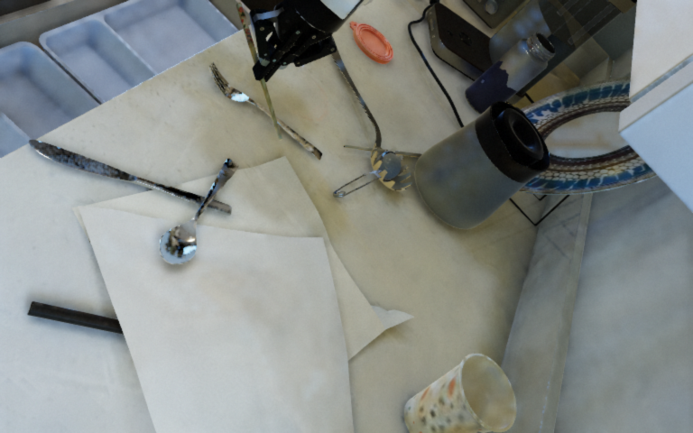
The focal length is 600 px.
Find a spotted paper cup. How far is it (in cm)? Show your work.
Pixel: (482, 389)
Opposite edges: (418, 392), (514, 392)
Size in pixels = 514 - 418 = 96 px
Physical size ≈ 11.0 cm
Depth = focal length · physical size / size in pixels = 600 · 11.0 / 96 = 68.8 cm
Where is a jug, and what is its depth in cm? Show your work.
Pixel: (477, 166)
Opposite edges: (455, 132), (506, 200)
Size in pixels = √((506 - 455)² + (200 - 132)²) = 85 px
Physical size ≈ 13.6 cm
Depth = focal length · physical size / size in pixels = 600 · 13.6 / 85 = 96.0 cm
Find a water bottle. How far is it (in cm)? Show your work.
Pixel: (505, 70)
Opposite edges: (498, 60), (522, 87)
Size in pixels = √((522 - 498)² + (87 - 60)²) = 36 px
Physical size ≈ 7.5 cm
Depth = focal length · physical size / size in pixels = 600 · 7.5 / 36 = 125.0 cm
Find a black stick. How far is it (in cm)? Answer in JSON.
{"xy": [78, 319], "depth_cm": 54.4}
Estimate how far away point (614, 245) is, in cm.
95.2
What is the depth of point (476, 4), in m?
1.568
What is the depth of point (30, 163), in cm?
61.0
